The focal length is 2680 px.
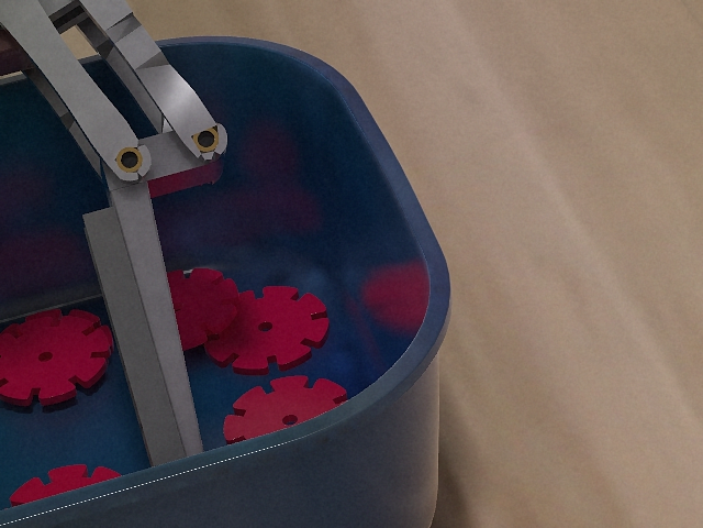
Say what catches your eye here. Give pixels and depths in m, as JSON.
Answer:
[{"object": "red notched disc", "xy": [85, 358], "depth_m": 0.673}]

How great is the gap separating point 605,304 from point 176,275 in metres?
0.112

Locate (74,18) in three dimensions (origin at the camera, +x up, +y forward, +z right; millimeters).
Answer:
(59, 646, -67)

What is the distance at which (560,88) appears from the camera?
752 millimetres

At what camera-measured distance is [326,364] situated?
0.666 meters

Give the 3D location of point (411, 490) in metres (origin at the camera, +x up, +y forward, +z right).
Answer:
(-0.050, 0.589, 0.013)

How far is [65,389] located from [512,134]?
0.152m

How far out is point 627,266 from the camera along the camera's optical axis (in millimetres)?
686

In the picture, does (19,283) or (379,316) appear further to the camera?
(19,283)

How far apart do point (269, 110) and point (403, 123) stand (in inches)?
3.29

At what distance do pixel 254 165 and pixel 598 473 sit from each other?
12.5cm

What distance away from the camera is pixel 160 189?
0.640m

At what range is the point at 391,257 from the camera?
0.627 meters

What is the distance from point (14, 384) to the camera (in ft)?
2.193

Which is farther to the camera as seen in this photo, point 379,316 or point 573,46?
point 573,46

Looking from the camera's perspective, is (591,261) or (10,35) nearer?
(10,35)

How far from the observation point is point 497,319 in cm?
67.7

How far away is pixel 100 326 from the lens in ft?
2.262
